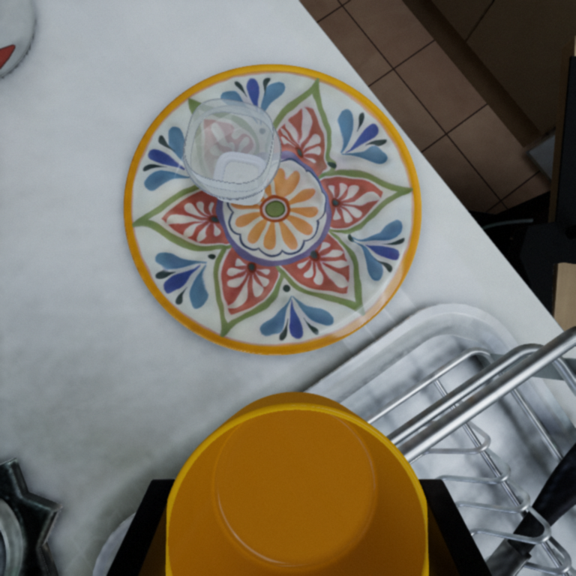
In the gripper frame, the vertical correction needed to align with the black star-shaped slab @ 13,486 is 146 mm down.
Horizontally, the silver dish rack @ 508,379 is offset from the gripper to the right.
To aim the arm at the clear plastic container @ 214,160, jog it 68 mm to the left and 106 mm up.
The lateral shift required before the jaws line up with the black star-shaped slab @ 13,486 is 228 mm to the left.
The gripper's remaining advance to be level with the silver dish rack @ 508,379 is 53 mm.
